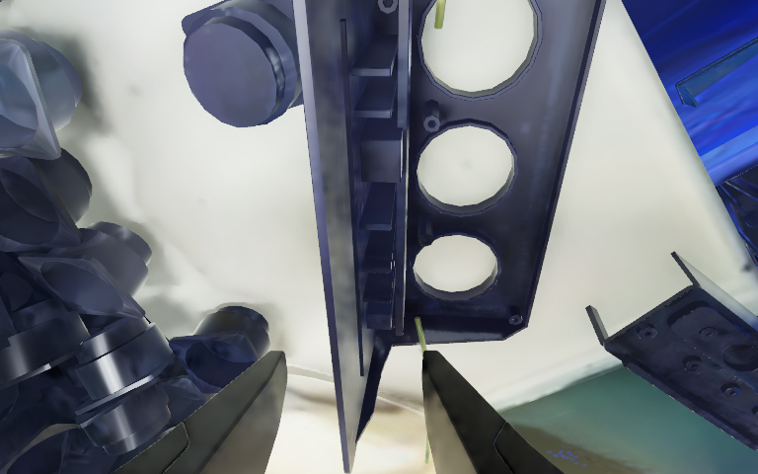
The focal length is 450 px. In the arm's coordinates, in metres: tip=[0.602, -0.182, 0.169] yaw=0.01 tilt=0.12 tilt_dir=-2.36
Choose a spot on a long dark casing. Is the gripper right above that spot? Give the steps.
Long dark casing: at (688, 347)
Going straight down, the gripper lands at: (381, 194)
Error right in the picture: about 0.140 m
Error up in the picture: about -0.057 m
Picture right, in the arm's axes = (cos(yaw), sin(yaw)) = (cos(0.01), sin(0.01)) = (1.000, 0.010)
Picture up, in the arm's axes = (-sin(yaw), cos(yaw)) = (-0.010, 1.000)
Move = error right * picture right + error up * picture up = 0.140 * (1.000, 0.010) + (-0.057) * (-0.010, 1.000) = (0.141, -0.056) m
Target = tip + move = (0.602, -0.182) + (0.141, -0.056) = (0.743, -0.238) m
Distance to move = sqrt(0.141^2 + (-0.056)^2) = 0.152 m
Lined up (within 0.02 m)? 0.152 >= 0.02, so no
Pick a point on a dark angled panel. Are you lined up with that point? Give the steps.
Dark angled panel: at (369, 61)
Going straight down, the gripper lands at: (381, 194)
Error right in the picture: about 0.000 m
Error up in the picture: about 0.066 m
Picture right, in the arm's axes = (cos(yaw), sin(yaw)) = (cos(0.01), sin(0.01)) = (1.000, 0.010)
Picture up, in the arm's axes = (-sin(yaw), cos(yaw)) = (-0.010, 1.000)
Move = error right * picture right + error up * picture up = 0.000 * (1.000, 0.010) + 0.066 * (-0.010, 1.000) = (-0.001, 0.066) m
Target = tip + move = (0.602, -0.182) + (-0.001, 0.066) = (0.601, -0.116) m
Distance to move = sqrt((-0.001)^2 + 0.066^2) = 0.066 m
Lined up (within 0.02 m)? 0.066 >= 0.02, so no
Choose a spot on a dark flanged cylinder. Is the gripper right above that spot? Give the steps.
Dark flanged cylinder: at (92, 289)
Going straight down, the gripper lands at: (381, 194)
Error right in the picture: about -0.145 m
Error up in the picture: about -0.052 m
Picture right, in the arm's axes = (cos(yaw), sin(yaw)) = (cos(0.01), sin(0.01)) = (1.000, 0.010)
Picture up, in the arm's axes = (-sin(yaw), cos(yaw)) = (-0.010, 1.000)
Move = error right * picture right + error up * picture up = -0.145 * (1.000, 0.010) + (-0.052) * (-0.010, 1.000) = (-0.144, -0.053) m
Target = tip + move = (0.602, -0.182) + (-0.144, -0.053) = (0.458, -0.235) m
Distance to move = sqrt((-0.144)^2 + (-0.053)^2) = 0.153 m
Lined up (within 0.02 m)? 0.153 >= 0.02, so no
